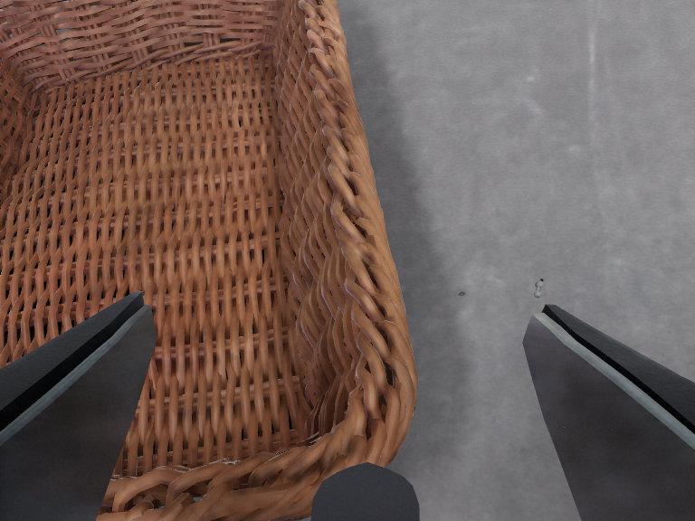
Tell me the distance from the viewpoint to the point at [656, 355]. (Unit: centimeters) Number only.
23.9
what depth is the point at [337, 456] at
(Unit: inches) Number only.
6.3
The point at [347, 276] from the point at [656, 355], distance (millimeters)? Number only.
124
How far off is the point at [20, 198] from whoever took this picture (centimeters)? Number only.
29.8
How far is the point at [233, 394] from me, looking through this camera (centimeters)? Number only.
22.9
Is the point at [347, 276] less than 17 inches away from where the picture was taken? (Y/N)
Y
